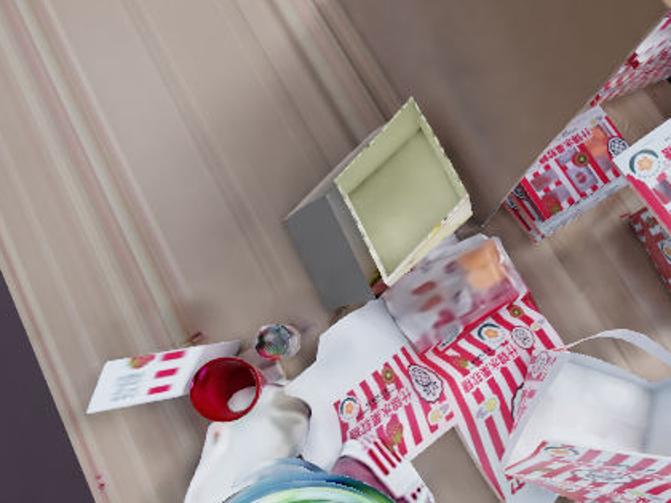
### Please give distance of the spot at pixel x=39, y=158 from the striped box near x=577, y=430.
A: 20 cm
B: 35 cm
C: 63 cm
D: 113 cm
D

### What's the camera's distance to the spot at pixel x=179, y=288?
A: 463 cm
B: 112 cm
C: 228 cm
B

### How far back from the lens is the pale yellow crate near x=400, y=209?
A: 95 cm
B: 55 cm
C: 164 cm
A

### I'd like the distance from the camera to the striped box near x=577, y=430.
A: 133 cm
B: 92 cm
B

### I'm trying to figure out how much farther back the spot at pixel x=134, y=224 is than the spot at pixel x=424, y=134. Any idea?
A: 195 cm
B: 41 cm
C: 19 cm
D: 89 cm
C

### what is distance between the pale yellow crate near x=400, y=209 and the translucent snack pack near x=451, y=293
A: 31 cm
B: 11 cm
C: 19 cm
C

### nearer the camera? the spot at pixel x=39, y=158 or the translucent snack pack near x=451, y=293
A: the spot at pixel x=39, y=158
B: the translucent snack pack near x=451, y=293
B

